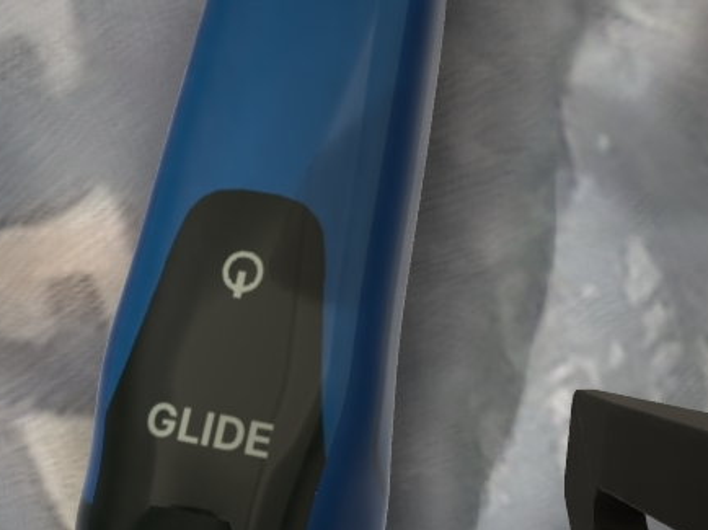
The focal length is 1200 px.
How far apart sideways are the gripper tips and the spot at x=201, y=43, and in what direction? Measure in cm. Roughly 1.3 cm to the left.
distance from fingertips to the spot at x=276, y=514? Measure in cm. The gap is 3.8 cm.
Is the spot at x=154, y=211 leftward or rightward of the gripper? Left.
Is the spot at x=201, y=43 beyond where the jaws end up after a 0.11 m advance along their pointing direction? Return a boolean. False
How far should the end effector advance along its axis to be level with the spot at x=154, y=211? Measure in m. Approximately 0.058 m.
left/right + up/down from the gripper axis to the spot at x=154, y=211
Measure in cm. Move 2.0 cm to the left and 1.0 cm up.
